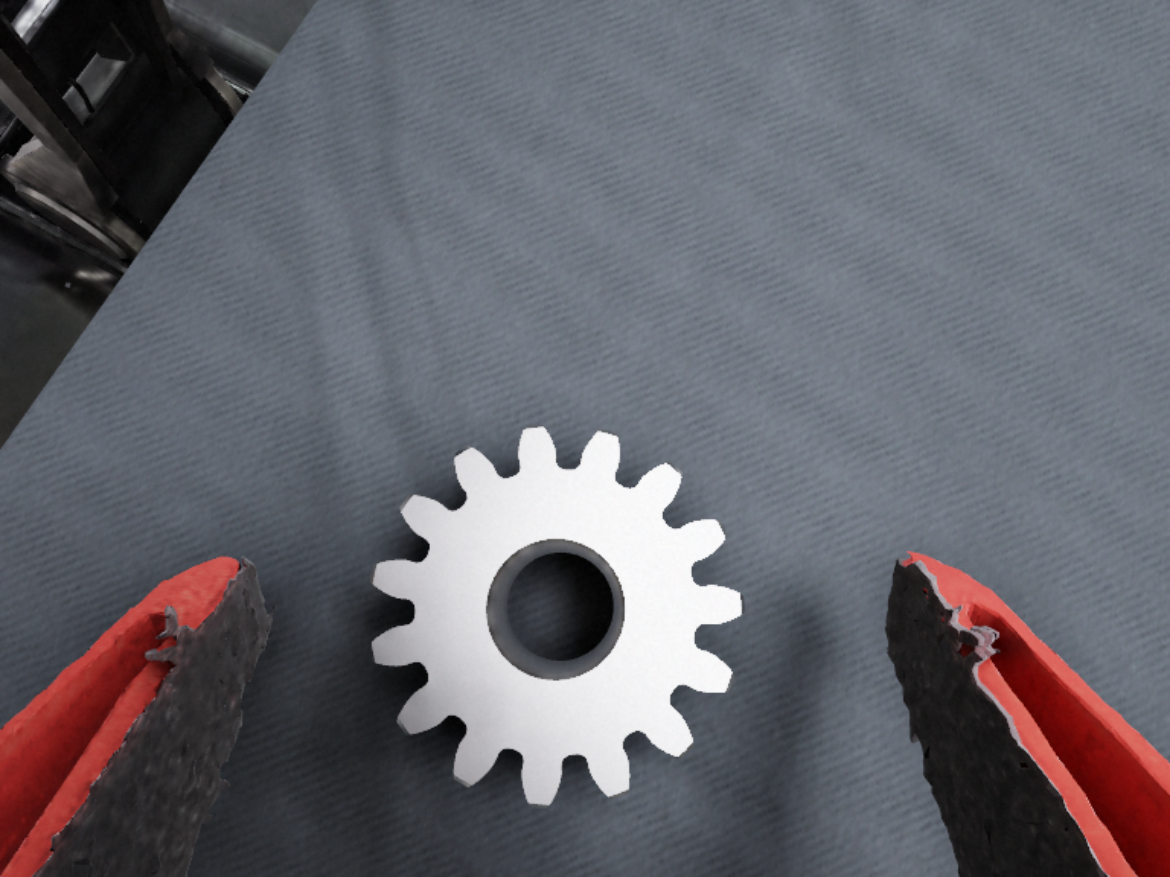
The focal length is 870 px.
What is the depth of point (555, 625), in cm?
12.2
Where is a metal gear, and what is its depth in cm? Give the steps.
Position in the image: (552, 725)
Edges: (552, 800), (560, 467)
Apparent span = √((560 − 552)² + (800 − 467)²) = 333 px
Actual span ≈ 3.6 cm
Distance = focal length × actual span / apparent span = 870 × 3.6 / 333 = 9.4 cm
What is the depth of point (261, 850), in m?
0.117
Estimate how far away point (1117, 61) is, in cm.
13.9
